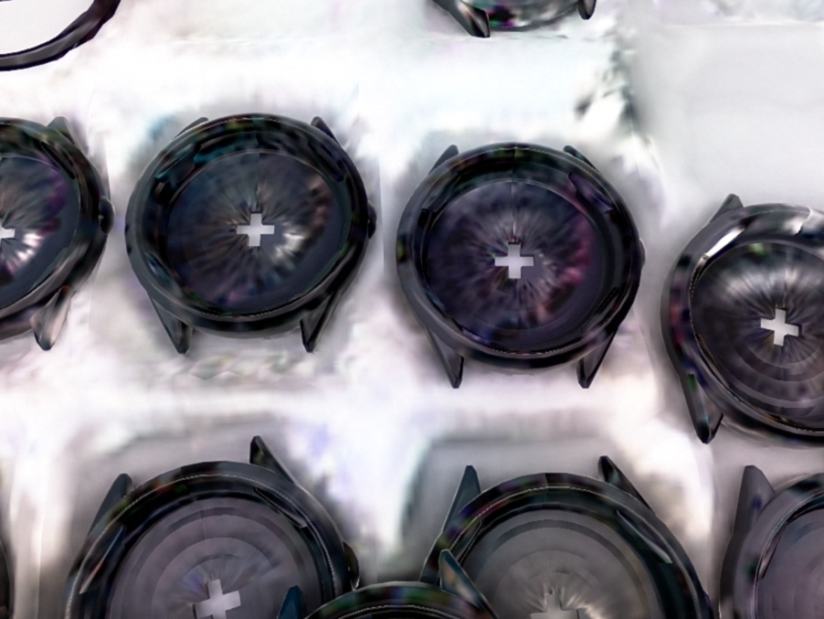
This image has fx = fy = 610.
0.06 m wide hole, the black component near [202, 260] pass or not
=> Yes
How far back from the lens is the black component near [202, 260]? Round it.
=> About 0.12 m.
